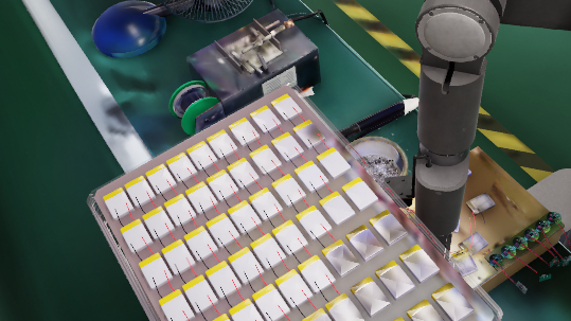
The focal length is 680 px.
### How far is the surface at (x=91, y=13) located from the black soldering iron at (x=400, y=109)? Say it as you would aloud.
fifty-seven centimetres

### Tell me if the desk fan at (x=140, y=32) is nearer to the camera than 60 centimetres.
no

### At what distance from the camera does the black soldering iron at (x=400, y=109) appear? Say it as you would aloud.
ninety-six centimetres

